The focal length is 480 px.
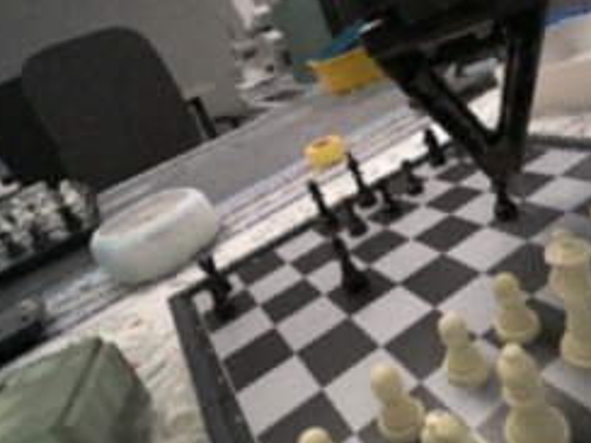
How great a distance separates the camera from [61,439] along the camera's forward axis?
197mm

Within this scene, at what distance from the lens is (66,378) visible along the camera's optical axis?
0.222 m

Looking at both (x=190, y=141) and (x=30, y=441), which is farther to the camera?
(x=190, y=141)

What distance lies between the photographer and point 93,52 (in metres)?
1.823

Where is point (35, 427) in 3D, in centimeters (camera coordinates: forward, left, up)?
(19.8, 9.1, -7.4)

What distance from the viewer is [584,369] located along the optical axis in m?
0.135

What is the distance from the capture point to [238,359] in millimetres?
226

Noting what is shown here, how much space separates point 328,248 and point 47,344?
0.773 feet

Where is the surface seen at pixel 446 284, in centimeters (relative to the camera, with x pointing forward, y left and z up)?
(20.5, -6.8, -2.7)

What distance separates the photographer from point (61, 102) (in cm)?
178.8

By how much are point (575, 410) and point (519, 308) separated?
3.7 cm

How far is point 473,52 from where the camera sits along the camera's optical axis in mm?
176

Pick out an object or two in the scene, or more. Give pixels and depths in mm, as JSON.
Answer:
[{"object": "pale green box", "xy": [42, 420], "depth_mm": 200}]

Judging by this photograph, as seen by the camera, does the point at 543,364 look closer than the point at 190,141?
Yes

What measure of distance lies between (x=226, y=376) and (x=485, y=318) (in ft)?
0.367

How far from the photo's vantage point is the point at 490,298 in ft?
0.605

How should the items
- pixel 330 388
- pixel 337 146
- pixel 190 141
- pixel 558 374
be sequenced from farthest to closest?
pixel 190 141 > pixel 337 146 > pixel 330 388 > pixel 558 374

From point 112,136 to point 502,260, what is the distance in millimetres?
1831
